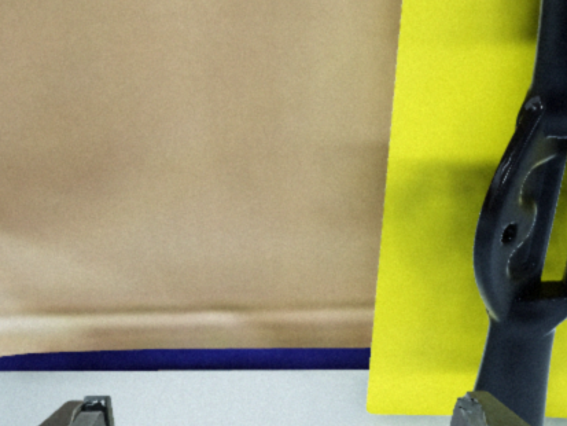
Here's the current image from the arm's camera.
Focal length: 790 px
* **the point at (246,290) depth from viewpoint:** 0.273 m.
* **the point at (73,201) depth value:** 0.239 m.
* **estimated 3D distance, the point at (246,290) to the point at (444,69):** 0.119 m.
